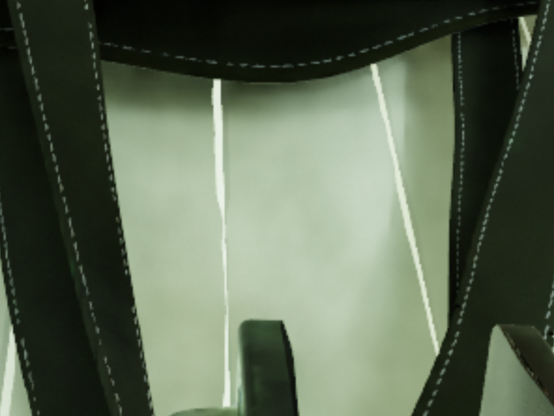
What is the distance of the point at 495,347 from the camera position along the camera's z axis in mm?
168

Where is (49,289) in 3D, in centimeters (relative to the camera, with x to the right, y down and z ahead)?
(-7.3, 2.6, 33.0)

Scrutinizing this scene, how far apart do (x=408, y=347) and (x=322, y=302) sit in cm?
3.7

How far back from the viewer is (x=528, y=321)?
31.7 centimetres

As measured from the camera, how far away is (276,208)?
1.427 ft

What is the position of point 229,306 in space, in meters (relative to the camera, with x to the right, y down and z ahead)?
(-0.018, 0.037, 0.393)

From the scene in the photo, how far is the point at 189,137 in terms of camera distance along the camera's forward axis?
45.0 centimetres

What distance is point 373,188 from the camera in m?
0.46

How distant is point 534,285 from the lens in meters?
0.33

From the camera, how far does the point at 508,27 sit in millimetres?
478

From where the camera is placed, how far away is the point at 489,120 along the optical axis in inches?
16.97

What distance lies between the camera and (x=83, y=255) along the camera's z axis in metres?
0.30

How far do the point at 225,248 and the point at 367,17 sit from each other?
140 mm

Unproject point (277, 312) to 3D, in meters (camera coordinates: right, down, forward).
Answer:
(0.000, 0.040, 0.397)
